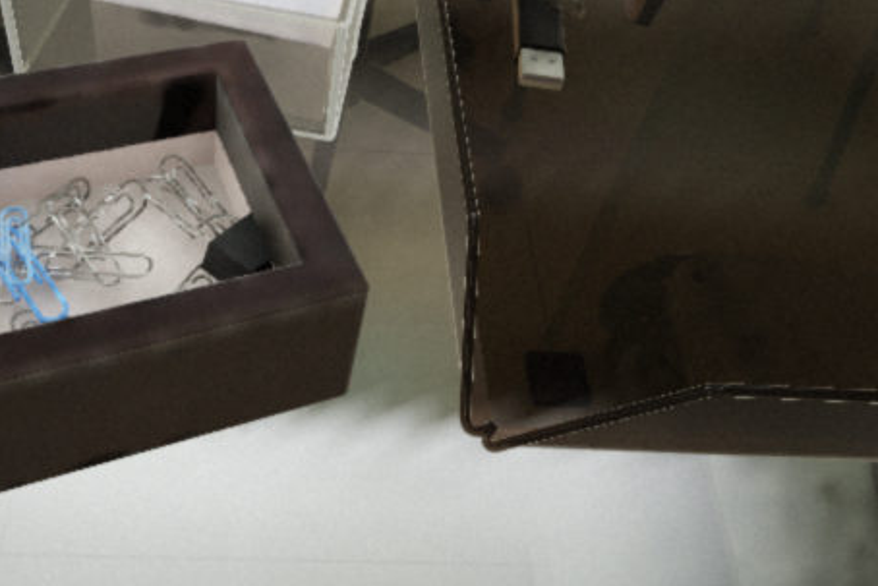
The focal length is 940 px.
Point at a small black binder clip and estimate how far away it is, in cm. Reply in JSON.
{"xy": [242, 254], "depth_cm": 19.4}
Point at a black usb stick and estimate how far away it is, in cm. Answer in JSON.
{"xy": [534, 45], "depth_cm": 27.2}
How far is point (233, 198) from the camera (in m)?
0.22
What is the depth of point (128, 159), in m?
0.22
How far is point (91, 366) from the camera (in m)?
0.16
